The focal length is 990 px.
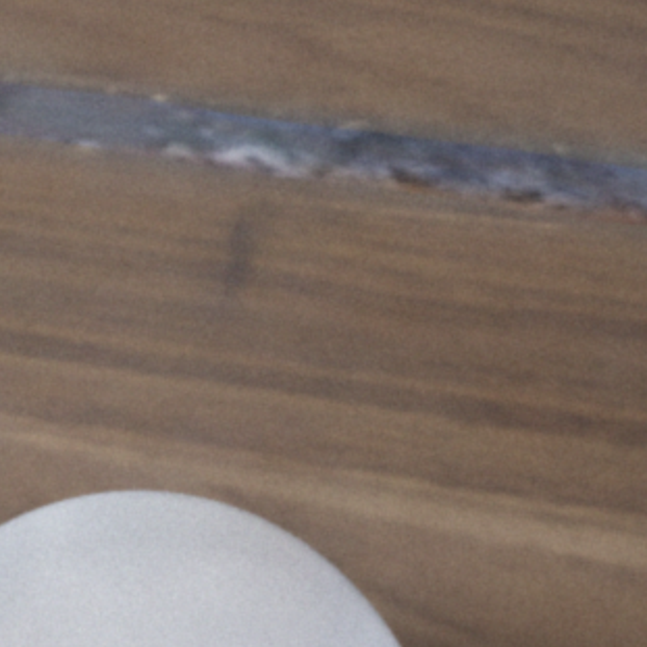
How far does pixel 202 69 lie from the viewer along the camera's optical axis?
0.22 m

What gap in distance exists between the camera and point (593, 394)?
180mm

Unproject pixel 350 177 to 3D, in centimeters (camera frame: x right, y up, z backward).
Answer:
(0.5, 3.0, -20.4)

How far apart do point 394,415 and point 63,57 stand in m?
0.11

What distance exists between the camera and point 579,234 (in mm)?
202

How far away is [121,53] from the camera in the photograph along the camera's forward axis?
0.22m

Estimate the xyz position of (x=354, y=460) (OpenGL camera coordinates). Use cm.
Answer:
(0.4, -2.2, -16.7)

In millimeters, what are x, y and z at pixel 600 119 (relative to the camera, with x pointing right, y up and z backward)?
(58, 44, -221)

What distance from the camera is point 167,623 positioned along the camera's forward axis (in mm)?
64

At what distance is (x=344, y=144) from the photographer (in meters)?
0.21

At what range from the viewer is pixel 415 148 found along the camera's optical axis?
0.691 feet

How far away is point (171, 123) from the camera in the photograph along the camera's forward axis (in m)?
0.21

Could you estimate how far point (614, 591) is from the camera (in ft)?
0.53
